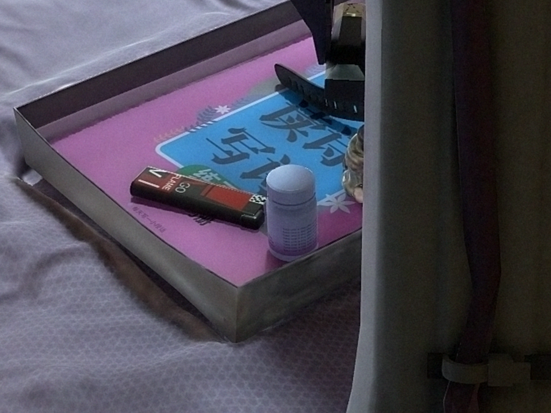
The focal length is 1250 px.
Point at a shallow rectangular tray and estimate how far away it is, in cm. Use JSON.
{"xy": [243, 37], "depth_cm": 85.0}
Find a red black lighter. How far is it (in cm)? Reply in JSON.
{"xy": [202, 194], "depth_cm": 70.5}
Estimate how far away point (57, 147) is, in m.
0.77
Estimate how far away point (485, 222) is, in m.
0.25
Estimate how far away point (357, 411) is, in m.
0.28
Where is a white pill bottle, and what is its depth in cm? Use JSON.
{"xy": [295, 241], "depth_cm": 65.6}
